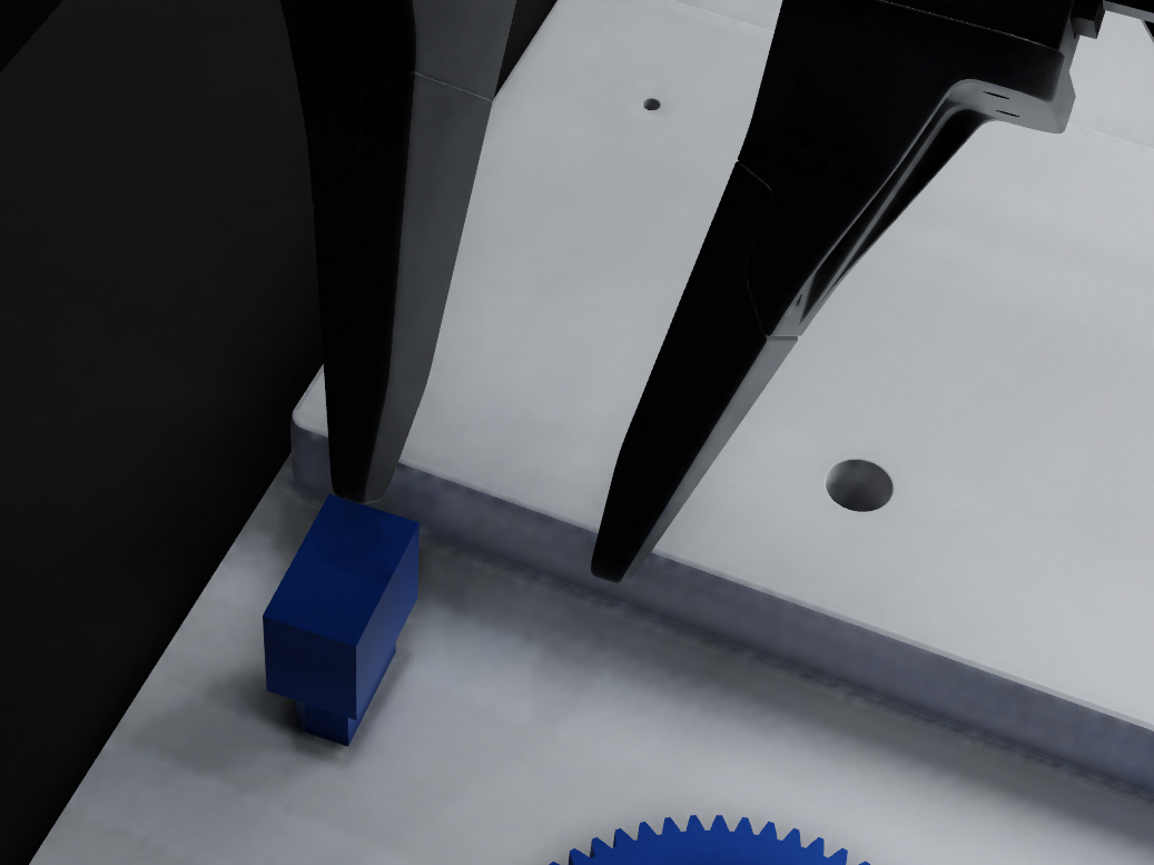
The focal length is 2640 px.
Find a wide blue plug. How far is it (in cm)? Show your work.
Location: (358, 593)
Edges: (296, 700), (389, 513)
Size in the image = sqrt((389 - 296)**2 + (700 - 513)**2) = 209 px
Physical size ~ 2.6 cm
Distance = focal length * physical size / size in the image = 2640 * 2.6 / 209 = 32.8 cm
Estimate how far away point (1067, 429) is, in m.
0.366
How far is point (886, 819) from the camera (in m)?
0.340
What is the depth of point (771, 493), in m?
0.356
